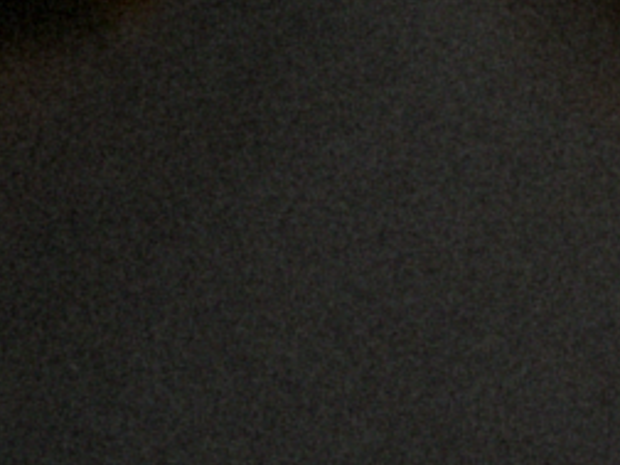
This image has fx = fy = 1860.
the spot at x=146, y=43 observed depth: 22.2 cm
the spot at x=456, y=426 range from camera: 17.2 cm
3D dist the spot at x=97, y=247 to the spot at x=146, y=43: 3.5 cm
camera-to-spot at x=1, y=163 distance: 20.8 cm
